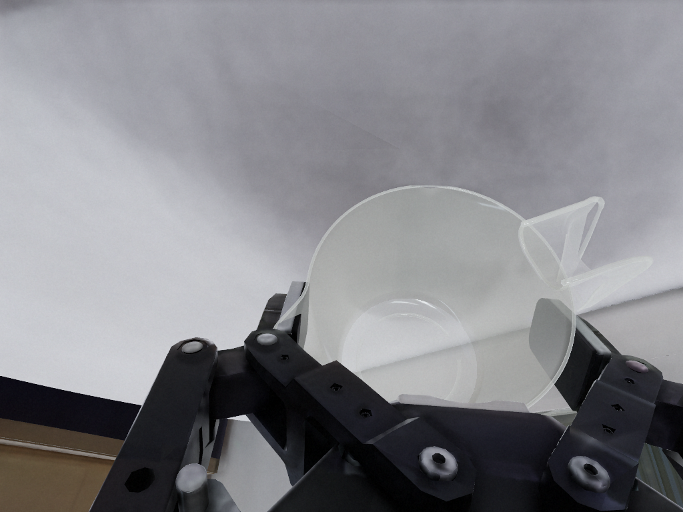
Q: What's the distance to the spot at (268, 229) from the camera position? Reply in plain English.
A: It's about 175 mm away.
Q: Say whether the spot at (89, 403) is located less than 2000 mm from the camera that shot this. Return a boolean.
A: True
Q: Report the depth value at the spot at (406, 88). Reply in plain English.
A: I'd estimate 116 mm.
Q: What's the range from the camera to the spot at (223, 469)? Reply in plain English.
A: About 926 mm.
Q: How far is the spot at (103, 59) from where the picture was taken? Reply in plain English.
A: Estimated at 114 mm.
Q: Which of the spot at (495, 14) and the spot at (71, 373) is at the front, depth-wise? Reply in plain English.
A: Pretty sure it's the spot at (495, 14).
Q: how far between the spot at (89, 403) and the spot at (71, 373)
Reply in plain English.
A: I'd say 485 mm.
